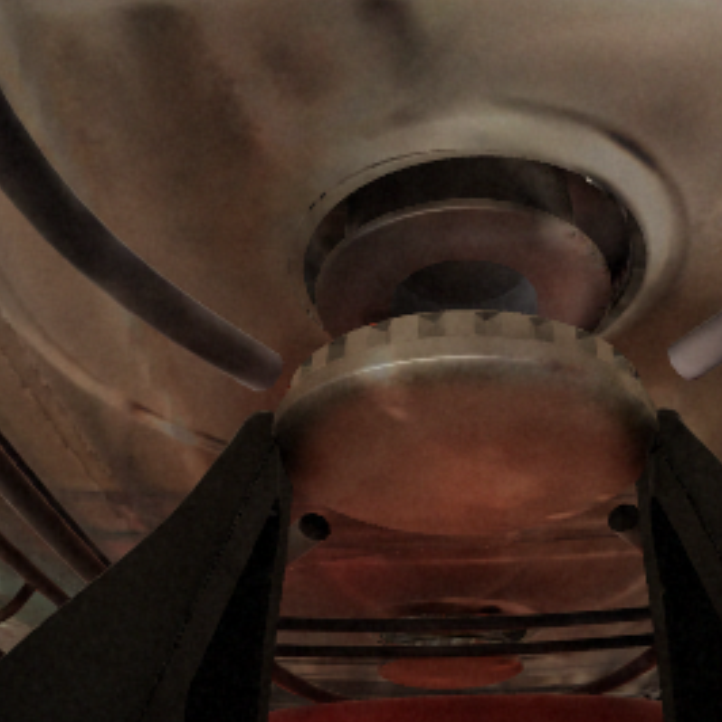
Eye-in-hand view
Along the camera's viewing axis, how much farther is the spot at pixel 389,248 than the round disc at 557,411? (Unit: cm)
Around 2.4 cm
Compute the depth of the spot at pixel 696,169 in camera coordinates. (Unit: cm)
Around 13.6 cm
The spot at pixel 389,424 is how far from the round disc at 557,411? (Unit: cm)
Around 2.2 cm
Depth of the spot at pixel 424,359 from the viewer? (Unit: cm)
Around 11.0 cm
